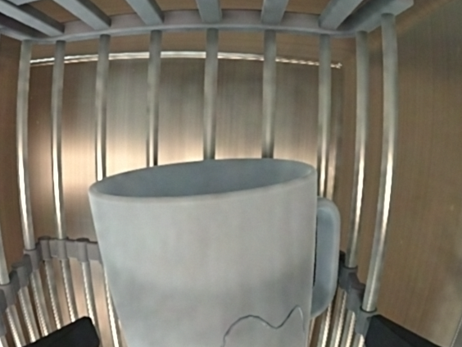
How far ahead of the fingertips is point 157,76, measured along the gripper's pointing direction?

8.3 centimetres.

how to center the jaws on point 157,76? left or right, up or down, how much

3.8 centimetres left; 8.5 centimetres up.

